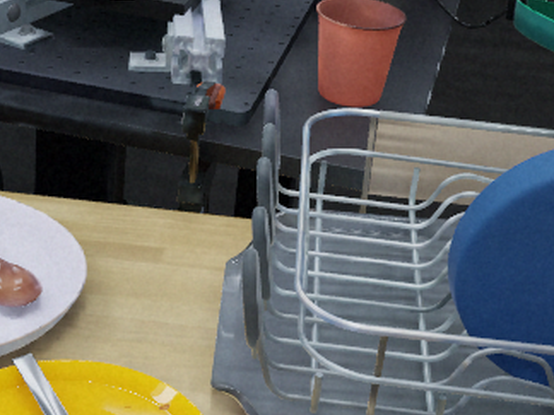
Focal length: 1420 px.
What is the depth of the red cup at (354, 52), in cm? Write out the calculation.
Actual size ≈ 6.6 cm
Edges: (318, 52), (393, 52)
Size in the image = 393 - 318 = 75 px
Depth = focal length * actual size / size in the image = 1420 * 6.6 / 75 = 125.0 cm
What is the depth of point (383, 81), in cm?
126.8
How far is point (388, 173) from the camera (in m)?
1.105
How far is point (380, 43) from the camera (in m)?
1.232
